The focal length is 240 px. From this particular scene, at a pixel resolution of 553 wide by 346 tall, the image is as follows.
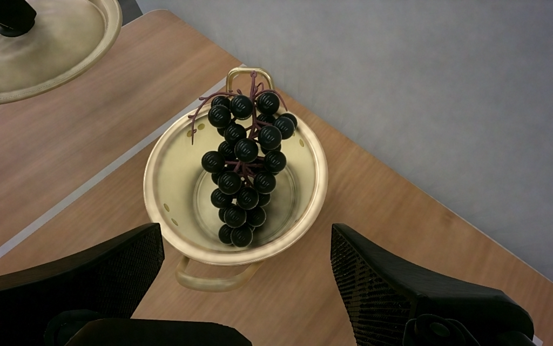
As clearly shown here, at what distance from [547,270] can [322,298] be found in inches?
8.78

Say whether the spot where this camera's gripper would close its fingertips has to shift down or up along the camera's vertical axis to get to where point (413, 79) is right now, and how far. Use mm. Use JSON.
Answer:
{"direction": "up", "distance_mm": 109}

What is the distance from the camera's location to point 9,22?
7.44 inches

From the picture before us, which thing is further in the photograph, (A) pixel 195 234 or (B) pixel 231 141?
(A) pixel 195 234

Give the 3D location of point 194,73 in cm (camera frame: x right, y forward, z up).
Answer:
(-12.3, 36.3, 14.9)

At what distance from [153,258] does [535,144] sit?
0.254 metres

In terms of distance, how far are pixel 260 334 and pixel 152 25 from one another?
19.03 inches

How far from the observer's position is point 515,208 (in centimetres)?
21.7

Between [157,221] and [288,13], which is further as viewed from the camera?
[288,13]

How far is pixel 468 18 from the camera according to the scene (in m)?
0.150

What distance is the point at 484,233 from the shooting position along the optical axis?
263 mm

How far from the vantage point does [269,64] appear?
326 millimetres

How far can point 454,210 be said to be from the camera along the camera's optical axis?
27.0cm

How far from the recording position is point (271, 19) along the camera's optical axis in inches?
10.54

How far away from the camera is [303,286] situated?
9.52 inches

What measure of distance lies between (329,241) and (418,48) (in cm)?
19.1

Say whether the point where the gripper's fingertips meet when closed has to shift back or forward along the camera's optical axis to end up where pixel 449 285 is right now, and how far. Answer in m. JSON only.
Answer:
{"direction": "back", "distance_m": 0.062}

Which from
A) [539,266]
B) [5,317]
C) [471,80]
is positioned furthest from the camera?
[539,266]

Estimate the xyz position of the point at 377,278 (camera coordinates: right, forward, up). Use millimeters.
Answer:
(29, 69, -30)

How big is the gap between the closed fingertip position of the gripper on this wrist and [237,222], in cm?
9.9

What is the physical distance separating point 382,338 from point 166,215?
0.186 metres

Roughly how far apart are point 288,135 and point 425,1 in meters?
0.131

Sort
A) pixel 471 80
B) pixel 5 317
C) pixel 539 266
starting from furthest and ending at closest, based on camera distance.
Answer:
pixel 539 266 → pixel 471 80 → pixel 5 317

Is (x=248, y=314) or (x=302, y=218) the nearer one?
(x=302, y=218)

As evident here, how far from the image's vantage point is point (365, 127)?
280 mm

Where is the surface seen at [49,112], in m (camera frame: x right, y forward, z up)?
(-0.313, 0.334, 0.083)

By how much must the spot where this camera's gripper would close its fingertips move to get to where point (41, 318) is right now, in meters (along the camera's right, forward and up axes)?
(-0.042, -0.062, -0.003)
